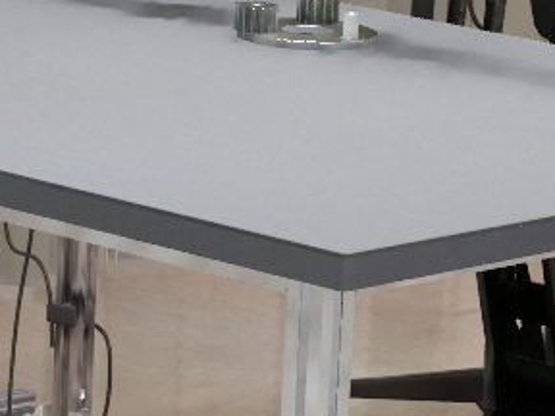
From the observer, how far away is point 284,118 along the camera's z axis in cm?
396.0

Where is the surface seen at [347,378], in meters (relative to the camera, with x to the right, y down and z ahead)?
(0.057, 0.137, 3.615)

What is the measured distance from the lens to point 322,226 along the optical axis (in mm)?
3526

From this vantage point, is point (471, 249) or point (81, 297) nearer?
point (471, 249)

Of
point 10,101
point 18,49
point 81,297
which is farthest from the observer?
point 81,297

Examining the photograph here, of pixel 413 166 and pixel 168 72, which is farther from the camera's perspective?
pixel 168 72

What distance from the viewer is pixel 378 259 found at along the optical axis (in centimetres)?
346.0

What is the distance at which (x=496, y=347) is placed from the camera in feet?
16.286

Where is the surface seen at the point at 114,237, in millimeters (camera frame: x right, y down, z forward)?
(-135, 25, 3724)

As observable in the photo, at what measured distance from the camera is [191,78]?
4131mm

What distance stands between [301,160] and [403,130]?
0.184 metres

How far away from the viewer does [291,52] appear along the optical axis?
4288mm

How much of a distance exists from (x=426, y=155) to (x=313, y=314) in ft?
0.968

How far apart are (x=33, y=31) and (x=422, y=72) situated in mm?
390

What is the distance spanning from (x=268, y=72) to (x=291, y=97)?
12.4cm

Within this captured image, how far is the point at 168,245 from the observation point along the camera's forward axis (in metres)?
3.557

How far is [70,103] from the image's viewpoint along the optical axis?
398.0 cm
